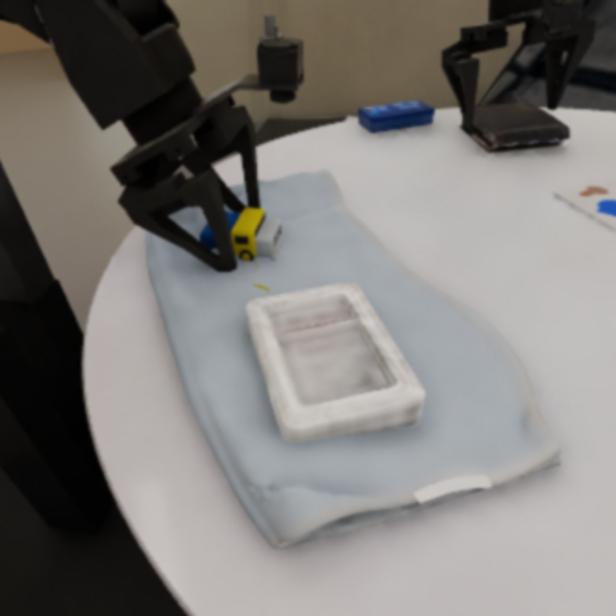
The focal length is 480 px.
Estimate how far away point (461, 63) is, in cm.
51.5
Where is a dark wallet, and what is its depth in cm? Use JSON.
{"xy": [520, 123], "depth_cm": 56.4}
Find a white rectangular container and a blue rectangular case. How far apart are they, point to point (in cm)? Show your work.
White rectangular container: at (330, 326), depth ≈ 29.0 cm
Blue rectangular case: at (369, 117), depth ≈ 61.6 cm
Gap in the image plane ≈ 30.8 cm
Depth gap = 61.6 − 29.0 = 32.6 cm
Distance = √(gap in the image plane² + depth gap²) = √(30.8² + 32.6²) = 44.8 cm
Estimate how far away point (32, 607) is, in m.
0.635
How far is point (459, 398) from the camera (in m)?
0.271
